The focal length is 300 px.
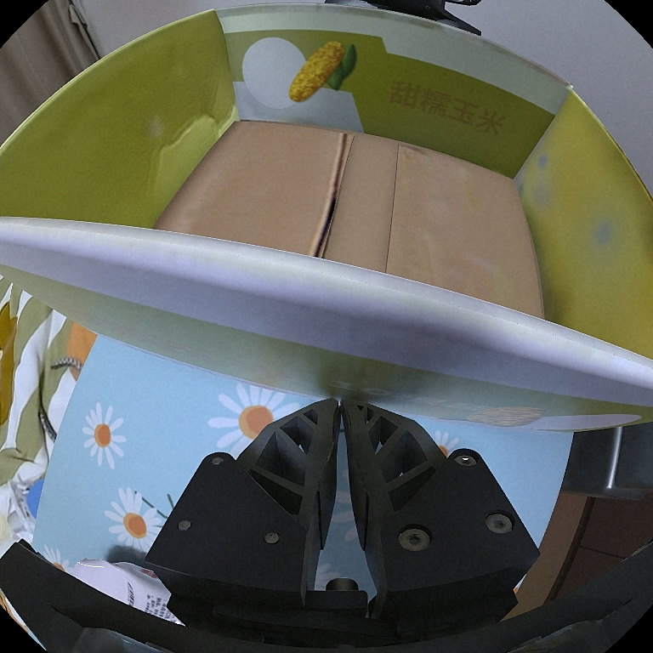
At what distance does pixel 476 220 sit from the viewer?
200 millimetres

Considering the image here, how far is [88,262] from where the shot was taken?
34 millimetres

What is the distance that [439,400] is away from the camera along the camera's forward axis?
0.075 m

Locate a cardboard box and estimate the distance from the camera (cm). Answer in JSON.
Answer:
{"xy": [434, 207], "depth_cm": 20.1}

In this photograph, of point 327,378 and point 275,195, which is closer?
point 327,378

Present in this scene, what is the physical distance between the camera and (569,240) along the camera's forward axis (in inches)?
6.12

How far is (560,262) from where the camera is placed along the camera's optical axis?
16.5cm

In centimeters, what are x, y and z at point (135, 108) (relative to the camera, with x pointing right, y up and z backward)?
(-11.2, 12.8, -11.4)

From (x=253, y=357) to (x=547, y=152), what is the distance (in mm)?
277

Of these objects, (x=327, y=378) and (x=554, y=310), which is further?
(x=554, y=310)

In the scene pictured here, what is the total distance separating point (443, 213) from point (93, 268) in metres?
0.219

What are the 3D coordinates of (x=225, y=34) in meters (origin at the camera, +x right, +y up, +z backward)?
(-0.084, 0.243, -0.149)

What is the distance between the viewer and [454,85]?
0.165 meters

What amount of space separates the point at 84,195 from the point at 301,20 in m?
0.200

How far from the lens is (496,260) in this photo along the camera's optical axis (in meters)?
0.187

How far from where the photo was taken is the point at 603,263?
120 millimetres

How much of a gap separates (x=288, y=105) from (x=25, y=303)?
58.6 centimetres

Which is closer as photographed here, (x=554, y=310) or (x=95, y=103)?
(x=95, y=103)
